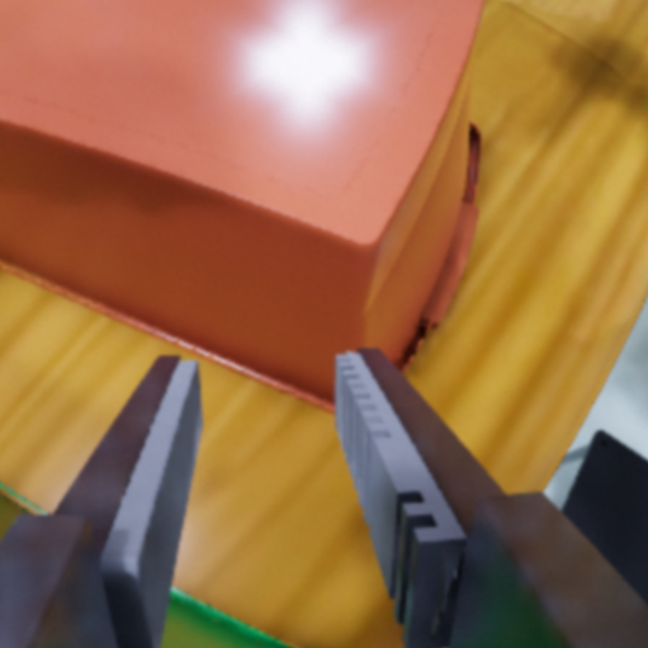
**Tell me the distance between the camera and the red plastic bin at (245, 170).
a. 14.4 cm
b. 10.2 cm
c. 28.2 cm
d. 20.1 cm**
d.

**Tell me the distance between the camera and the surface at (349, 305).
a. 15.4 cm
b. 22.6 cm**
b.

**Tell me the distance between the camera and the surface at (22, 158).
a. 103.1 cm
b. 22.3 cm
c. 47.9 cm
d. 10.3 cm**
b.

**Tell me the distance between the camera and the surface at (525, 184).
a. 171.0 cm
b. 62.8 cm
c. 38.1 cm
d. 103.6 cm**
c.

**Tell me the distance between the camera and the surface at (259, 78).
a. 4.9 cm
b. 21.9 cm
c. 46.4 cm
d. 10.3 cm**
b.

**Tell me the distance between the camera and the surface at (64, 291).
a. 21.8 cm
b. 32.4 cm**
b.

